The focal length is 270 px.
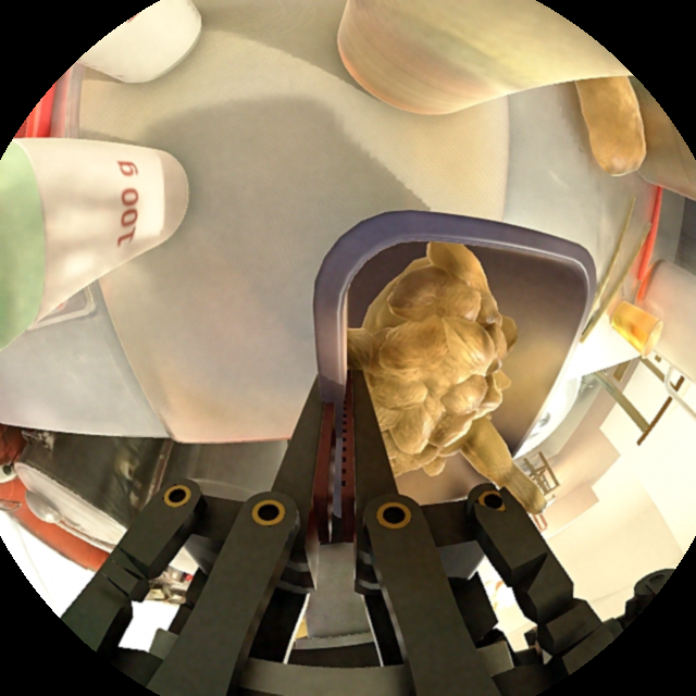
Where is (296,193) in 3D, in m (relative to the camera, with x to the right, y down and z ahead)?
(-0.028, -0.085, 0.132)

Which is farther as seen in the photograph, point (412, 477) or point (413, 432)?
point (412, 477)

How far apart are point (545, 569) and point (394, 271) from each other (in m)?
0.151

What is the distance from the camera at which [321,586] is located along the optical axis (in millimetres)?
256

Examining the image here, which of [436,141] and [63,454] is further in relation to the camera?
[63,454]

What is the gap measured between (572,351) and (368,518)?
123mm

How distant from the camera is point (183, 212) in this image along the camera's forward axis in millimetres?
115

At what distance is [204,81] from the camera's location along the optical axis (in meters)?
0.082

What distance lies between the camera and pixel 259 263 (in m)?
0.150

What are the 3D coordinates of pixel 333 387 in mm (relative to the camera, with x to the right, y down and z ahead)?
(-5, 13, 87)

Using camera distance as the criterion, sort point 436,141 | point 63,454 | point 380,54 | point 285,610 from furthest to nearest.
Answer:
point 63,454, point 436,141, point 380,54, point 285,610

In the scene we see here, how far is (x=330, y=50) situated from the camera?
0.085m

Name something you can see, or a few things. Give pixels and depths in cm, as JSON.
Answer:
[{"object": "translucent yellow container", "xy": [636, 335], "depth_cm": 21.2}]

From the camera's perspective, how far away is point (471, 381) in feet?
0.339

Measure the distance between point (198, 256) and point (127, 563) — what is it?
0.156 m

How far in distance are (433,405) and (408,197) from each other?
0.117 m

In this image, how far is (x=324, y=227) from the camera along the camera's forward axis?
5.71 inches

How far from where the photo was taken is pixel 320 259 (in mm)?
155
